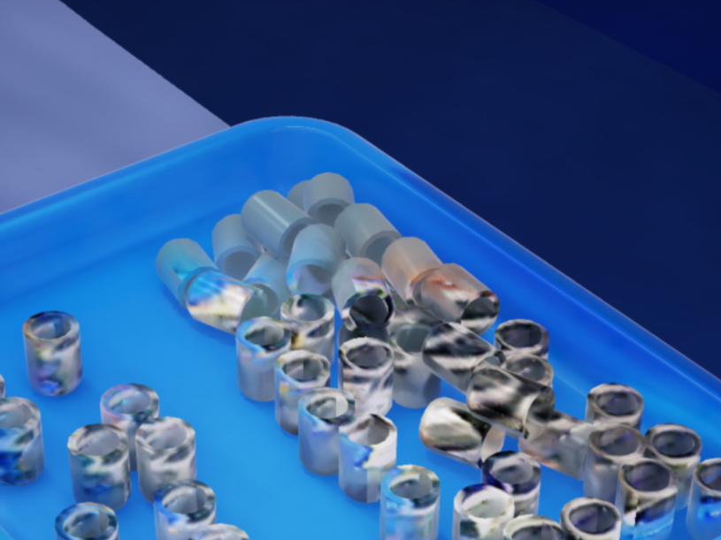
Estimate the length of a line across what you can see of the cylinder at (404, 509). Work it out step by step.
True size ~ 2.4 cm
Edge pixels: (380, 509), (438, 511)
Size in the image = sqrt((438 - 380)**2 + (511 - 509)**2) = 58 px
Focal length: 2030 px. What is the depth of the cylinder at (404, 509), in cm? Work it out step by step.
Depth = focal length * true size / size in the image = 2030 * 2.4 / 58 = 84.0 cm
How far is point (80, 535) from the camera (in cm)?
82.3
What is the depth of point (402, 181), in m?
1.009
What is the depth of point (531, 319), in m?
0.956
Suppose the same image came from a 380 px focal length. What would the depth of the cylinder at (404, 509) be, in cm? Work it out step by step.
Depth = focal length * true size / size in the image = 380 * 2.4 / 58 = 15.7 cm
